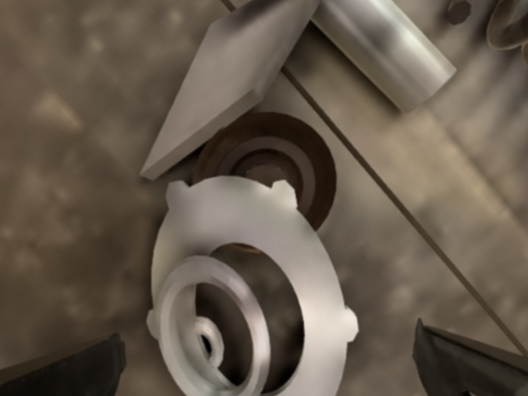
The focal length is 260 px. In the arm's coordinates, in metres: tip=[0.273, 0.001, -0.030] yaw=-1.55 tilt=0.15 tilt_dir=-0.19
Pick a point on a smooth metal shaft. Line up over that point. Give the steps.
Smooth metal shaft: at (350, 3)
Spot straight below the gripper: (269, 313)
Gap right in the picture ≈ 0.025 m
Gap up in the picture ≈ 0.107 m
Picture right, in the arm's axes = (cos(yaw), sin(yaw)) = (cos(-1.55), sin(-1.55)) = (0.021, -1.000)
Picture up, in the arm's axes = (-sin(yaw), cos(yaw)) = (1.000, 0.021)
Move = gap right × picture right + gap up × picture up = 0.025 × (0.021, -1.000) + 0.107 × (1.000, 0.021) = (0.108, -0.023) m
New position = tip + move = (0.273, 0.001) + (0.108, -0.023) = (0.381, -0.022) m
Distance to move = √(0.108² + (-0.023)²) = 0.110 m
Already lined up (within 0.02 m)? 0.110 ≥ 0.02, so no
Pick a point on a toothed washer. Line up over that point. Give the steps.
Toothed washer: at (326, 328)
Spot straight below the gripper: (269, 313)
Gap right in the picture ≈ 0.020 m
Gap up in the picture ≈ 0.000 m
Picture right, in the arm's axes = (cos(yaw), sin(yaw)) = (cos(-1.55), sin(-1.55)) = (0.021, -1.000)
Picture up, in the arm's axes = (-sin(yaw), cos(yaw)) = (1.000, 0.021)
Move = gap right × picture right + gap up × picture up = 0.020 × (0.021, -1.000) + 0.000 × (1.000, 0.021) = (0.000, -0.020) m
New position = tip + move = (0.273, 0.001) + (0.000, -0.020) = (0.273, -0.019) m
Distance to move = √(0.000² + (-0.020)²) = 0.02000 m
Already lined up (within 0.02 m)? 0.02000 ≥ 0.02, so no
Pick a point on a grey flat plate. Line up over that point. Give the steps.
Grey flat plate: at (269, 22)
Spot straight below the gripper: (269, 313)
Gap right in the picture ≈ -0.001 m
Gap up in the picture ≈ 0.101 m
Picture right, in the arm's axes = (cos(yaw), sin(yaw)) = (cos(-1.55), sin(-1.55)) = (0.021, -1.000)
Picture up, in the arm's axes = (-sin(yaw), cos(yaw)) = (1.000, 0.021)
Move = gap right × picture right + gap up × picture up = -0.001 × (0.021, -1.000) + 0.101 × (1.000, 0.021) = (0.101, 0.003) m
New position = tip + move = (0.273, 0.001) + (0.101, 0.003) = (0.374, 0.004) m
Distance to move = √(0.101² + 0.003²) = 0.101 m
Already lined up (within 0.02 m)? 0.101 ≥ 0.02, so no
